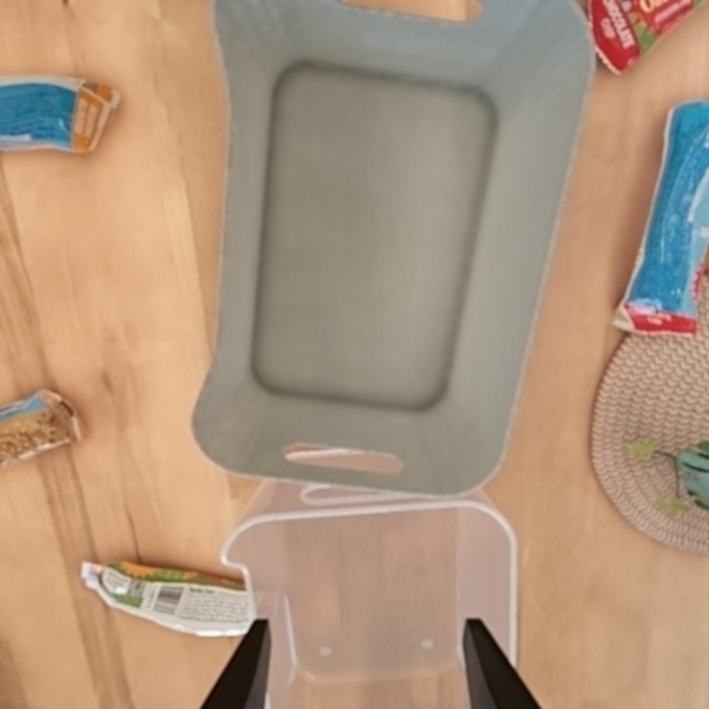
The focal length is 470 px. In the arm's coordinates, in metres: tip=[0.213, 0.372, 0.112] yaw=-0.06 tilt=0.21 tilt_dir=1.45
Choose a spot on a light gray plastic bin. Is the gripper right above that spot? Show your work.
Light gray plastic bin: at (371, 285)
Going straight down, the gripper lands at: (355, 384)
Error right in the image ≈ 0.009 m
Error up in the image ≈ 0.059 m
Image right, in the arm's axes = (cos(yaw), sin(yaw)) = (cos(-0.06), sin(-0.06)) = (0.998, -0.060)
Image up, in the arm's axes = (-sin(yaw), cos(yaw)) = (0.060, 0.998)
Move = error right * image right + error up * image up = 0.009 * (0.998, -0.060) + 0.059 * (0.060, 0.998) = (0.013, 0.058) m
Target = tip + move = (0.213, 0.372) + (0.013, 0.058) = (0.226, 0.430) m
Length of the move = sqrt(0.013^2 + 0.058^2) = 0.059 m
Lined up (within 0.02 m)? 0.059 >= 0.02, so no
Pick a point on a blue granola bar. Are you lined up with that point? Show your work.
Blue granola bar: at (684, 193)
Going straight down, the gripper lands at: (355, 384)
Error right in the image ≈ 0.165 m
Error up in the image ≈ 0.106 m
Image right, in the arm's axes = (cos(yaw), sin(yaw)) = (cos(-0.06), sin(-0.06)) = (0.998, -0.060)
Image up, in the arm's axes = (-sin(yaw), cos(yaw)) = (0.060, 0.998)
Move = error right * image right + error up * image up = 0.165 * (0.998, -0.060) + 0.106 * (0.060, 0.998) = (0.171, 0.096) m
Target = tip + move = (0.213, 0.372) + (0.171, 0.096) = (0.384, 0.468) m
Length of the move = sqrt(0.171^2 + 0.096^2) = 0.196 m
Lined up (within 0.02 m)? 0.196 >= 0.02, so no
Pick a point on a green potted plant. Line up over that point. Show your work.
Green potted plant: at (694, 460)
Going straight down, the gripper lands at: (355, 384)
Error right in the image ≈ 0.172 m
Error up in the image ≈ -0.025 m
Image right, in the arm's axes = (cos(yaw), sin(yaw)) = (cos(-0.06), sin(-0.06)) = (0.998, -0.060)
Image up, in the arm's axes = (-sin(yaw), cos(yaw)) = (0.060, 0.998)
Move = error right * image right + error up * image up = 0.172 * (0.998, -0.060) + (-0.025) * (0.060, 0.998) = (0.170, -0.035) m
Target = tip + move = (0.213, 0.372) + (0.170, -0.035) = (0.383, 0.337) m
Length of the move = sqrt(0.170^2 + (-0.035)^2) = 0.174 m
Lined up before the move (within 0.02 m)? 0.174 >= 0.02, so no
